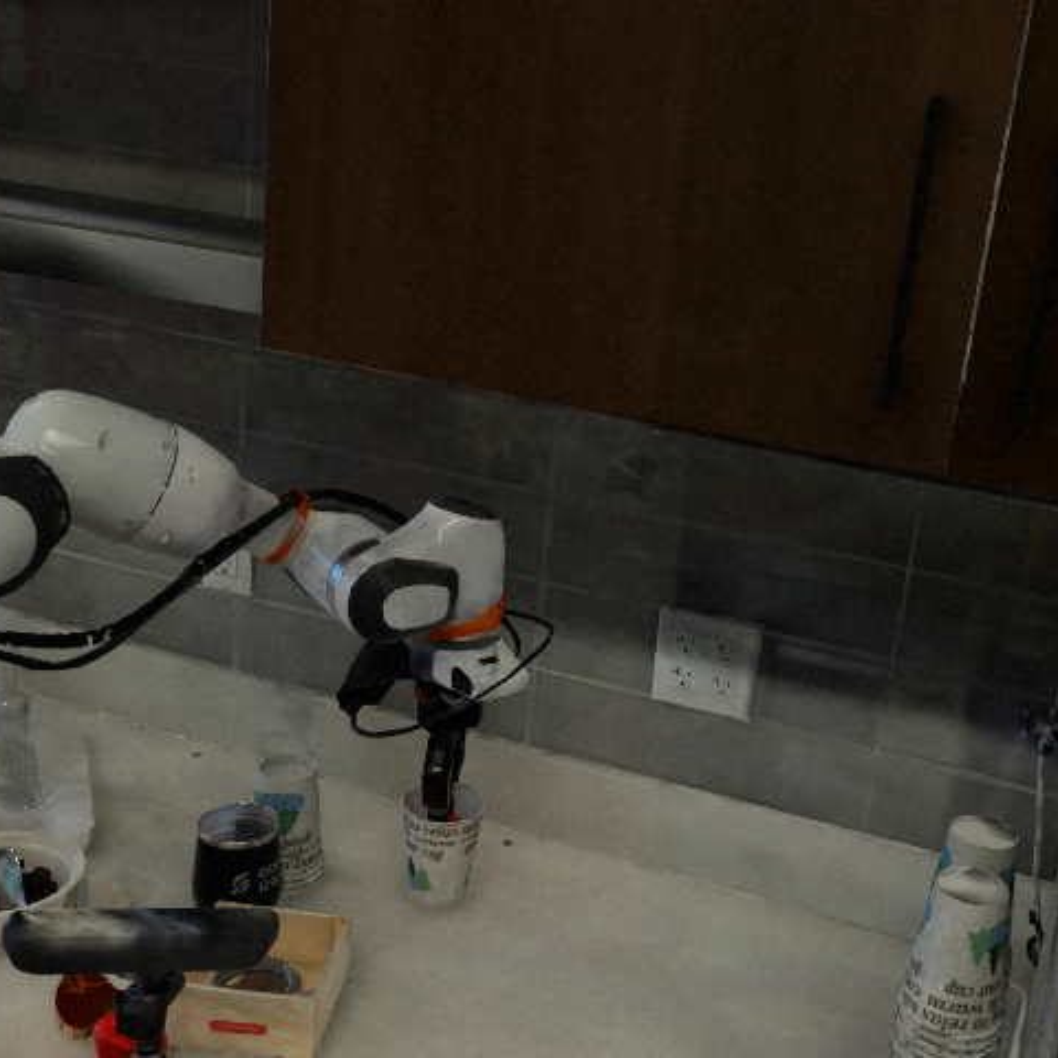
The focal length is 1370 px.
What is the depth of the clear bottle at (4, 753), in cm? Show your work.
True size ≈ 10.9 cm
Edge pixels: (0, 721), (12, 813)
Size in the image = sqrt((12 - 0)^2 + (813 - 721)^2) = 93 px
Distance = focal length * true size / size in the image = 1370 * 10.9 / 93 = 160.6 cm
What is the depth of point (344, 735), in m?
1.694
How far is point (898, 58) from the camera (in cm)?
97.1
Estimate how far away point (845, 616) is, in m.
1.463
